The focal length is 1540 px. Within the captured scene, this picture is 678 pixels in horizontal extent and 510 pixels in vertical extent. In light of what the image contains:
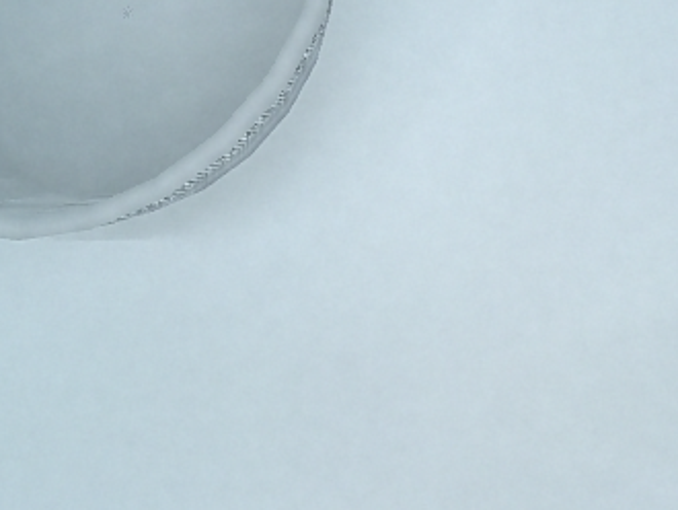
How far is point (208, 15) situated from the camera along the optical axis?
27.2 centimetres

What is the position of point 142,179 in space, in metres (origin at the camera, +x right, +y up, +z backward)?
(-0.033, 0.013, -0.266)

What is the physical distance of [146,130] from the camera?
10.60 inches

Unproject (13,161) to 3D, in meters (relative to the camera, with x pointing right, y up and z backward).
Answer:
(-0.058, 0.017, -0.278)

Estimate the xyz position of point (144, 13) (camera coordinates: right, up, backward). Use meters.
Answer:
(-0.035, 0.043, -0.278)

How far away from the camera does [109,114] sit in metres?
0.273

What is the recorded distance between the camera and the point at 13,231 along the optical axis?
25.0 centimetres

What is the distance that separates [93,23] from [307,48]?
0.190 ft

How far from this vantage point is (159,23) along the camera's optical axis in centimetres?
27.6

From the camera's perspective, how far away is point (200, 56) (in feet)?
0.886

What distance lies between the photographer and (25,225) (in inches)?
9.81

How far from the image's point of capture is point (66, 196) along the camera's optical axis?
10.51 inches

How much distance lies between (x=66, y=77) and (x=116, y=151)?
0.020m

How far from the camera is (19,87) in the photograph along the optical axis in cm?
28.4
